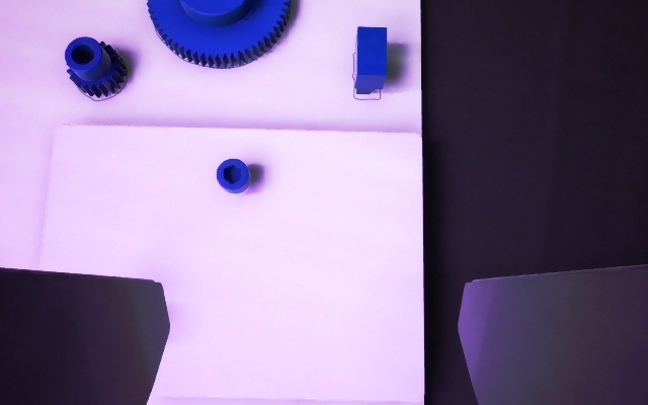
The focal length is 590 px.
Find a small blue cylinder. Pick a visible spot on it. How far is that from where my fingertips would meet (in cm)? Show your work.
Where the fingertips would meet: pixel (313, 302), depth: about 10.9 cm
Small blue cylinder: pixel (232, 177), depth: about 22.6 cm
Ahead = object depth - fingertip depth = 22.6 - 10.9 = 11.7 cm
Right of the fingertips: about -3.3 cm
Down from the fingertips: about -2.8 cm
Total distance = sqrt(ahead^2 + right^2 + down^2) = sqrt(11.7^2 + (-3.3)^2 + (-2.8)^2) = 12.5 cm
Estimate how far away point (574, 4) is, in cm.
27.4
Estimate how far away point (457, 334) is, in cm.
24.5
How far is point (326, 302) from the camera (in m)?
0.228
